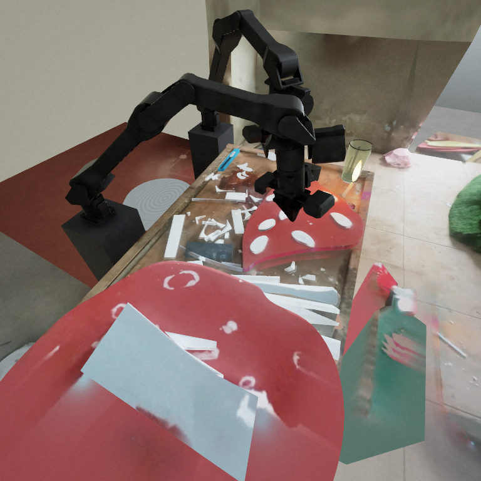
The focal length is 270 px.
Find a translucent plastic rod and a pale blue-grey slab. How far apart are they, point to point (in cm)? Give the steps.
Translucent plastic rod: at (193, 255), depth ~ 61.0 cm
Pale blue-grey slab: at (230, 416), depth ~ 33.1 cm
Gap across the image ~ 20.7 cm
Depth gap = 61.0 - 33.1 = 27.9 cm
Straight-line distance = sqrt(gap across the image**2 + depth gap**2) = sqrt(20.7**2 + 27.9**2) = 34.7 cm
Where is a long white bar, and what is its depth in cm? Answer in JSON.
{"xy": [176, 228], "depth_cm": 68.7}
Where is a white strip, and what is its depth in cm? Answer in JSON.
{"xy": [325, 295], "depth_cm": 53.6}
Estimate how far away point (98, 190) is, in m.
0.62
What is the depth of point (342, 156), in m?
0.50
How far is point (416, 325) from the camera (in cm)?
59.0
